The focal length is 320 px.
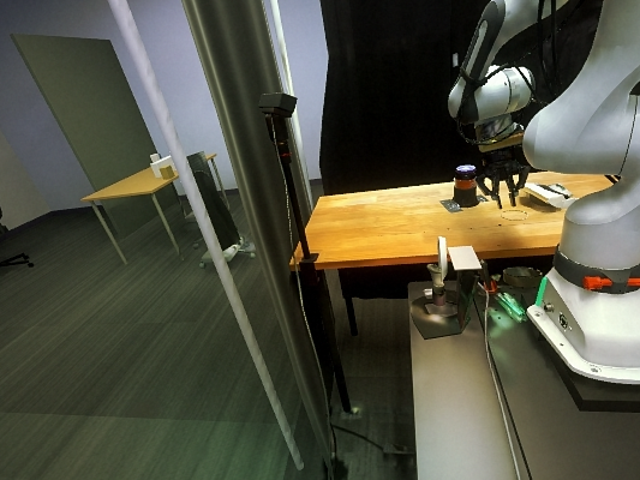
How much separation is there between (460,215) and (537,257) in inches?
38.97

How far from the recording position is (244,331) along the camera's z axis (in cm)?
94.5

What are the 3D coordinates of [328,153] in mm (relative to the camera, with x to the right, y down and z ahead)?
(49, -464, 1706)

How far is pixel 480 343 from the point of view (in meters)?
0.66

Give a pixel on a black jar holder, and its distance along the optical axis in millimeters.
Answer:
(468, 202), 1167 millimeters

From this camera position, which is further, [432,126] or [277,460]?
[432,126]

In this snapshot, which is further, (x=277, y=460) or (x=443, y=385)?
(x=277, y=460)

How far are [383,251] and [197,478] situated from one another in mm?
1243

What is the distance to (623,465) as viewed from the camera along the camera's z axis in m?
0.42

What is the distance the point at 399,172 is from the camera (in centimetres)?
167.2

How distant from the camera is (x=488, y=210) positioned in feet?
3.67

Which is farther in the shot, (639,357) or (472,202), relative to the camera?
(472,202)

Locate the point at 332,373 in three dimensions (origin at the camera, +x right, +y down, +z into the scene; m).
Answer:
(0.064, 0.677, 1.610)

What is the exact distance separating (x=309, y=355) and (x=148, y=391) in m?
1.16

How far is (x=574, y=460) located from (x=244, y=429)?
4.592 feet

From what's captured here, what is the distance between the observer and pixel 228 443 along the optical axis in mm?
1456

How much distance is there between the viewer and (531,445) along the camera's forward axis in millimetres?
465

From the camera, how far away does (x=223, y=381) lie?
1.77 metres
